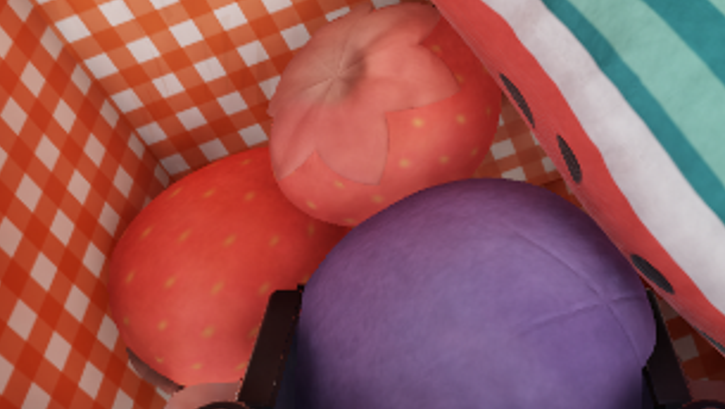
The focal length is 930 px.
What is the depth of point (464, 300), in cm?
15.0
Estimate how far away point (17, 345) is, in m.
0.163
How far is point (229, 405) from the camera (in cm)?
14.3
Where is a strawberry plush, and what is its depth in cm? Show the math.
Location: (343, 101)
Edge pixels: (338, 16), (412, 192)
Apparent size = √((412 − 338)² + (192 − 16)²) = 191 px
Actual size ≈ 3.7 cm
Depth = focal length × actual size ÷ apparent size = 930 × 3.7 ÷ 191 = 18.0 cm
